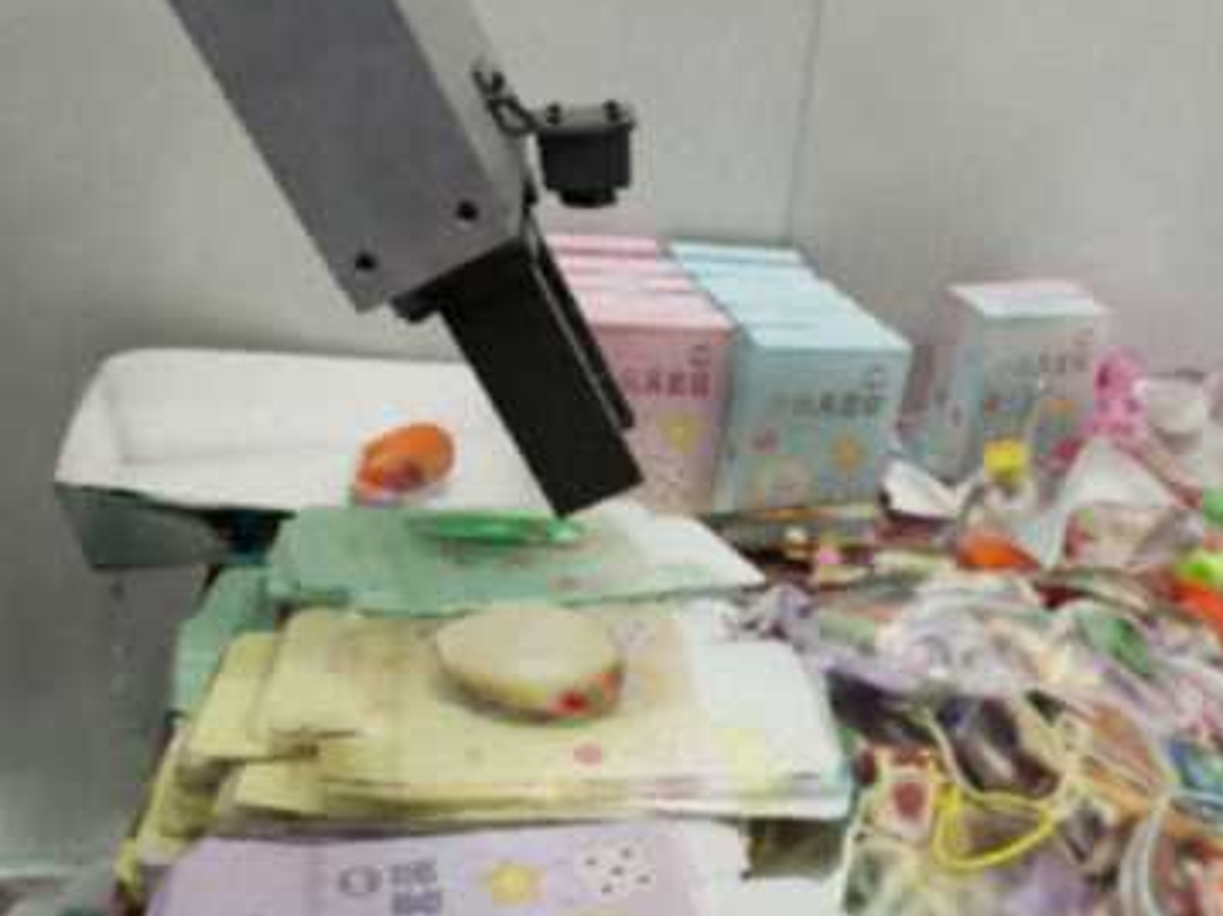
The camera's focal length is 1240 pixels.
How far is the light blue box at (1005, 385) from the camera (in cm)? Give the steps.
Actual span ≈ 6.8 cm
Edge pixels: (953, 376), (1092, 402)
Apparent span = √((1092 - 953)² + (402 - 376)²) = 141 px
Distance = focal length × actual span / apparent span = 1240 × 6.8 / 141 = 59.8 cm
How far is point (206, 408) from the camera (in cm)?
59.1
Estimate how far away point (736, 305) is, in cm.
52.9
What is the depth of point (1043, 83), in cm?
59.4
